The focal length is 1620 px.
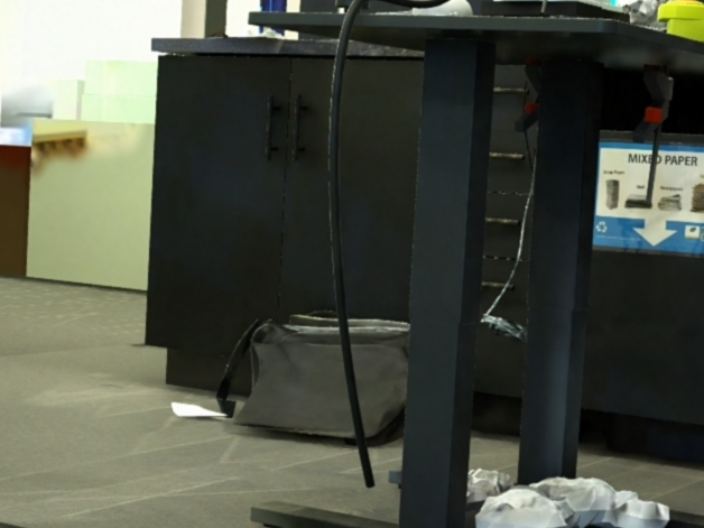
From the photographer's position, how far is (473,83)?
236.3 centimetres

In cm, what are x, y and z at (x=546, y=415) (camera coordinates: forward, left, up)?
(275.6, -33.1, -25.7)

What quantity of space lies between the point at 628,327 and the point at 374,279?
0.63 meters

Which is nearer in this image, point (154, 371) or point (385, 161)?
point (385, 161)

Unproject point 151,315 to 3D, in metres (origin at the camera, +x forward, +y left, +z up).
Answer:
(4.064, 0.500, -0.129)

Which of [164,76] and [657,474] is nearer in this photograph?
[657,474]

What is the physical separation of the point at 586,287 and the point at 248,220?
1319mm

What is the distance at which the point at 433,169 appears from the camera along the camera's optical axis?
240.2 centimetres

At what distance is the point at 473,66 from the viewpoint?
2.36m

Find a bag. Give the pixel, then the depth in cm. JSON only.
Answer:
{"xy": [315, 380], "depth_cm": 350.7}

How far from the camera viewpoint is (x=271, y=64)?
3849mm

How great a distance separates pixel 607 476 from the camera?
125.69 inches

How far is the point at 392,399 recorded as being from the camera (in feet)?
11.22

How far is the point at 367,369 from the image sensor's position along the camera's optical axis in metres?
3.50

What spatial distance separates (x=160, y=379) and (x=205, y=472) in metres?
1.25

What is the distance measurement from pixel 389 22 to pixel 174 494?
956 mm

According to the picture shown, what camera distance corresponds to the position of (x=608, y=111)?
11.801 feet

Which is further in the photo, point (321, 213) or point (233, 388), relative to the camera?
point (233, 388)

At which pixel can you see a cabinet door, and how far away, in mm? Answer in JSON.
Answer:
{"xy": [192, 286], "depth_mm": 3994}
